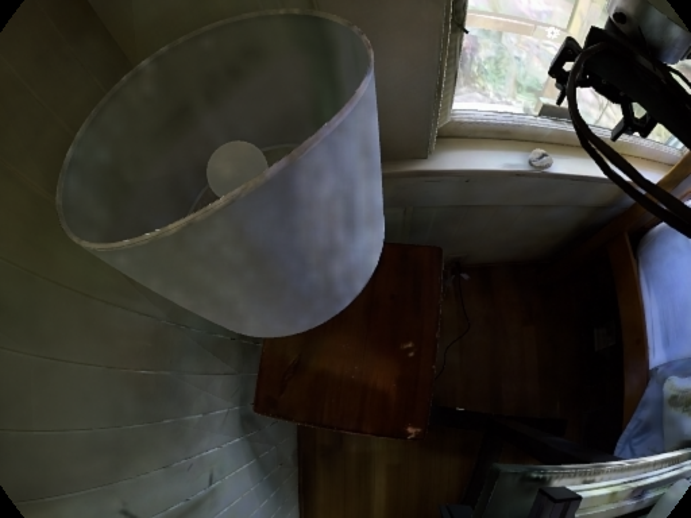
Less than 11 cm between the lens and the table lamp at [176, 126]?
Nope.
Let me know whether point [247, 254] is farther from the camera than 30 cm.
Nope.
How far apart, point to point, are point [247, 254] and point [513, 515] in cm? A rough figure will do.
35 cm.
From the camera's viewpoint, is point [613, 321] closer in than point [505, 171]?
Nope.
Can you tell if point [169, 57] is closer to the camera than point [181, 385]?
Yep.
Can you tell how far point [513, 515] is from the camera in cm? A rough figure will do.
17 cm.
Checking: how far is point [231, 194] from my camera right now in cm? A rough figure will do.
10 cm.
